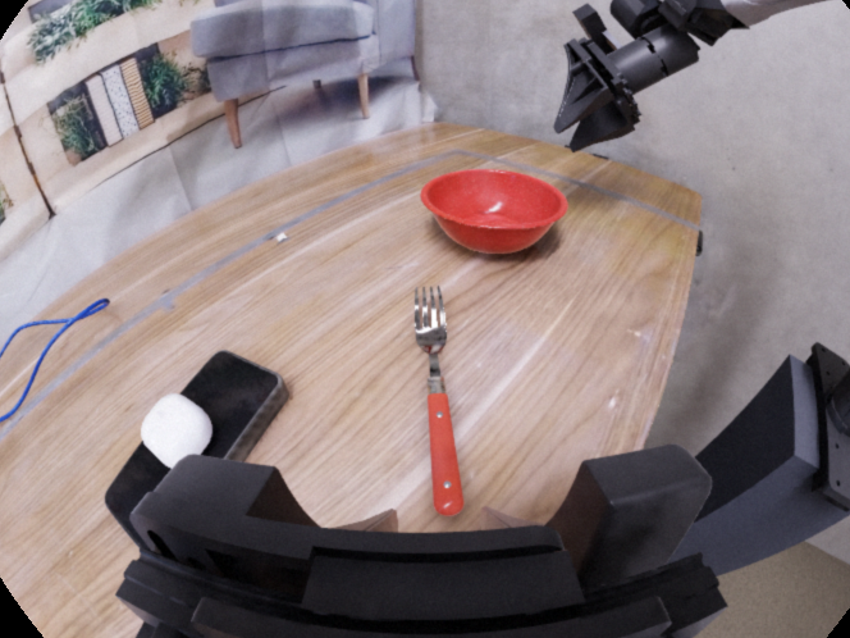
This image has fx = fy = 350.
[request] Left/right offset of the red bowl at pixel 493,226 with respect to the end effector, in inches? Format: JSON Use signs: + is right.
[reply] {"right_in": 2.0}
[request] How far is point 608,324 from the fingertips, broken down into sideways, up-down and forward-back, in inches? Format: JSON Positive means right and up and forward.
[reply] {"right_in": 6.1, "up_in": 1.2, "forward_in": 6.6}
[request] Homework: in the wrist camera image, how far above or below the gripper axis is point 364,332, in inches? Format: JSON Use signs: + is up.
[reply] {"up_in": 0.9}
